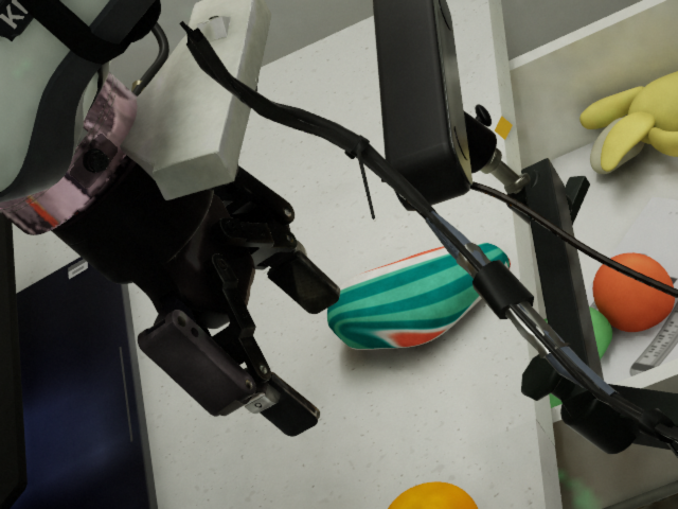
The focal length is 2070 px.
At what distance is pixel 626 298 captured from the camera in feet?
4.627

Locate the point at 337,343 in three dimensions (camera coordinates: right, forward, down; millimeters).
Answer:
(-1, 1335, 57)

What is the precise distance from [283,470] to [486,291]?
18.28 inches

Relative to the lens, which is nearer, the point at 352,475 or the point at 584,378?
the point at 584,378

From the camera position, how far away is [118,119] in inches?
39.06

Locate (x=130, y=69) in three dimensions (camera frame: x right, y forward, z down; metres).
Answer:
(-0.172, 1.710, -0.153)

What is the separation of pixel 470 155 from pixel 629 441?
180 mm

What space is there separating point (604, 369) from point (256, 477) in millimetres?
281

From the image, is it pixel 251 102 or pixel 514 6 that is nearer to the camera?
pixel 251 102

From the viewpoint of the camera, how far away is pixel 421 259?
1283 mm

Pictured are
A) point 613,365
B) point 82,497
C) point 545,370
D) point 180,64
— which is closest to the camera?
point 545,370

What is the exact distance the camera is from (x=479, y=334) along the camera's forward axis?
1.270 metres

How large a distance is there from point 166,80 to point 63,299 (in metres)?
0.532

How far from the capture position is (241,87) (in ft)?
2.732

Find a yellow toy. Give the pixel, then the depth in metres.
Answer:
(660,128), 1.541 metres

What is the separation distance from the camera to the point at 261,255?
1097 mm

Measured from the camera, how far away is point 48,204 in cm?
98.8

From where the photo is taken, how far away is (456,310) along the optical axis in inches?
49.90
